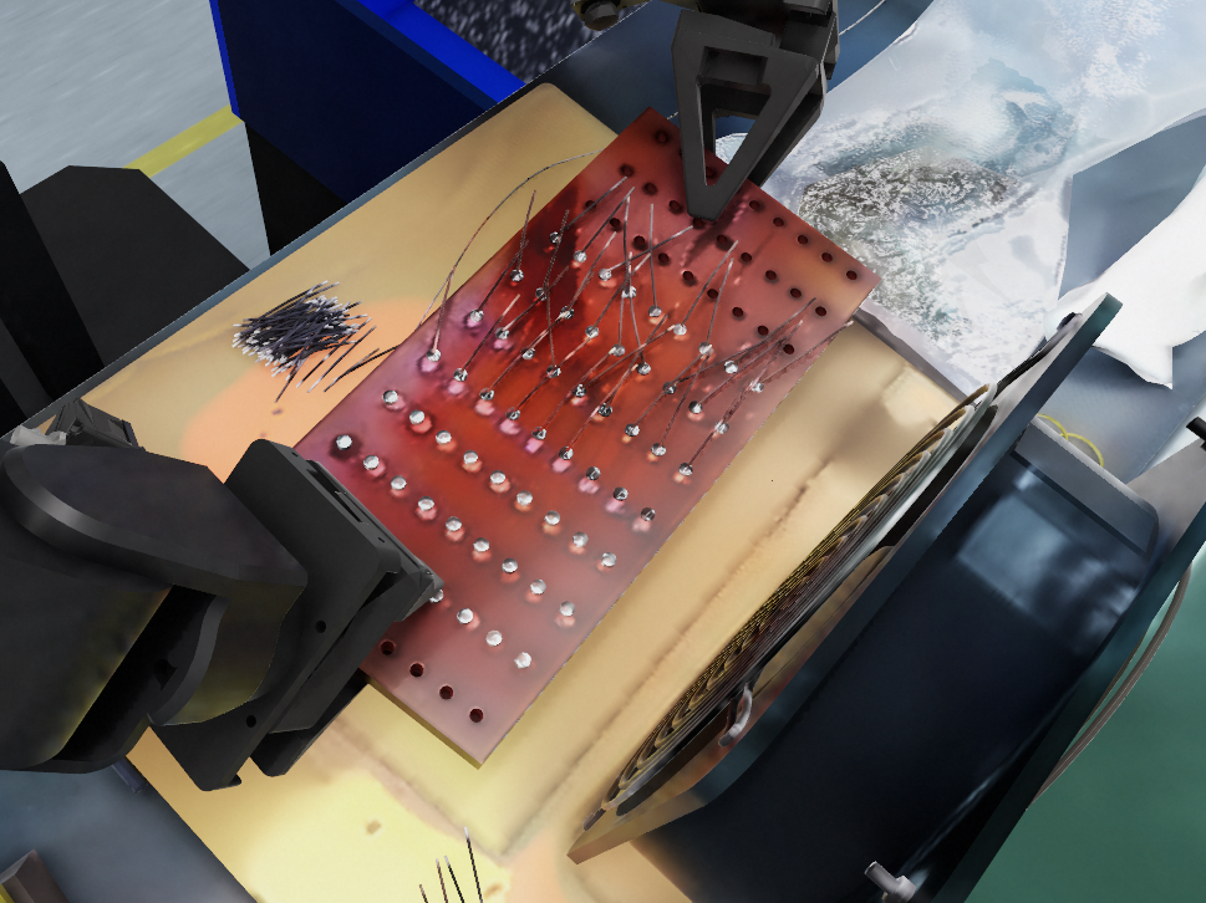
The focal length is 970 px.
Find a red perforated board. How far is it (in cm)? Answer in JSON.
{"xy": [683, 336], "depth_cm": 45.8}
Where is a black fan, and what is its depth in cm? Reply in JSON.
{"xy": [957, 674], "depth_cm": 25.1}
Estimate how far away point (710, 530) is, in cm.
48.2
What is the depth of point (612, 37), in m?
0.628
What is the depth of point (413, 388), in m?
0.433
